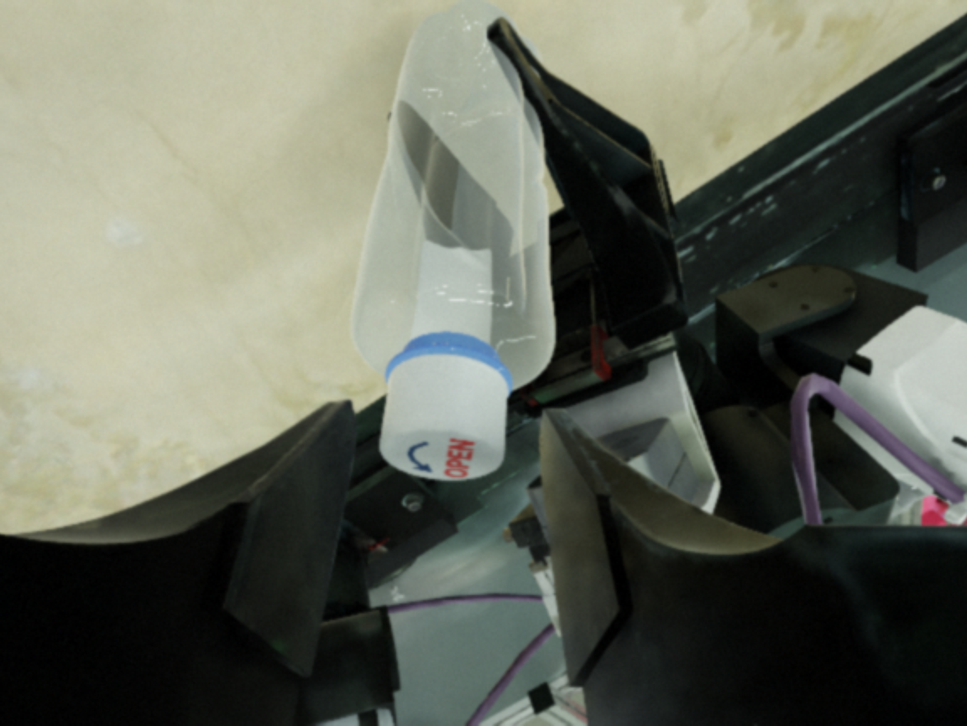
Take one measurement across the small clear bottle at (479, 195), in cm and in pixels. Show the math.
True size ~ 5.1 cm
Edge pixels: (376, 187), (546, 201)
Apparent size = sqrt((546 - 376)**2 + (201 - 187)**2) = 171 px
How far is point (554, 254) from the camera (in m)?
0.247
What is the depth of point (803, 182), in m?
0.392
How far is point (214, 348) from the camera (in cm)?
34.0
